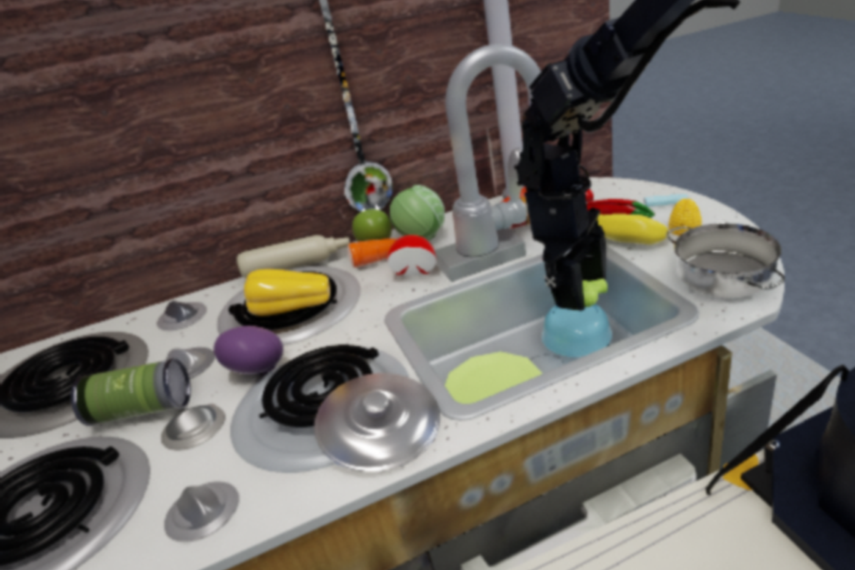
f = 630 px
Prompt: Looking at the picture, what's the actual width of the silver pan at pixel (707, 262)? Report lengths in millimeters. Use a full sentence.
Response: The real-world width of the silver pan at pixel (707, 262) is close to 96 mm.

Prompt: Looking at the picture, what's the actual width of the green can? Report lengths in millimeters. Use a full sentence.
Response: The real-world width of the green can is close to 42 mm.

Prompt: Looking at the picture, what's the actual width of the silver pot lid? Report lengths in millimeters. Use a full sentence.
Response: The real-world width of the silver pot lid is close to 97 mm.

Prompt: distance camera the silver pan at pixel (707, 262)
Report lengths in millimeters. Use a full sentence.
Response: From the lens, the silver pan at pixel (707, 262) is about 650 mm away.

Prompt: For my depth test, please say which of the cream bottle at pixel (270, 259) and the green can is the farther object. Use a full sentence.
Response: Comparing the cream bottle at pixel (270, 259) with the green can, the object at greater depth is the cream bottle.

